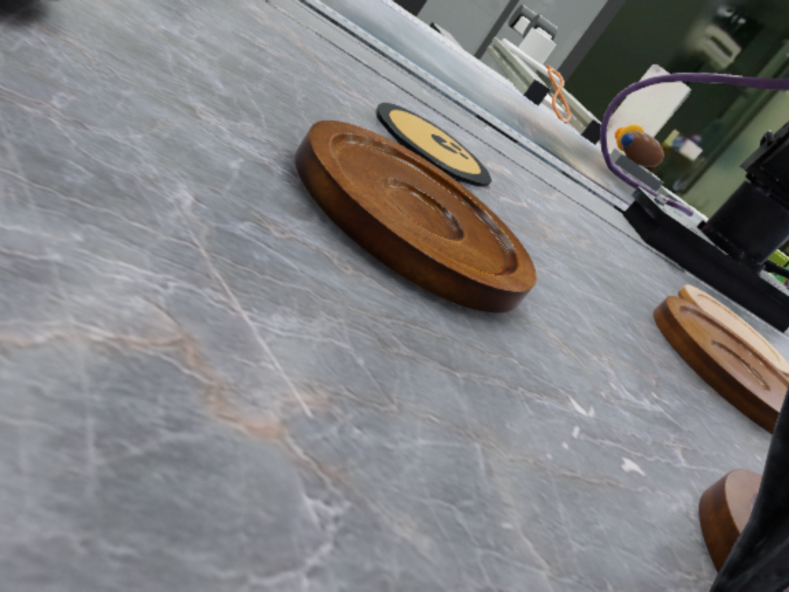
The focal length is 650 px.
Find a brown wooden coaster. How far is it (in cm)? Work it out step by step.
Pixel: (351, 176)
Edge pixels: (301, 143), (527, 293)
Span in the image = √((527 − 301)² + (293 − 143)²) = 271 px
Actual span ≈ 10.1 cm
Depth = focal length × actual span / span in the image = 650 × 10.1 / 271 = 24.2 cm
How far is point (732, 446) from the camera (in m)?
0.28
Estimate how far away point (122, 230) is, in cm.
15.4
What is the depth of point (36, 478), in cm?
9.5
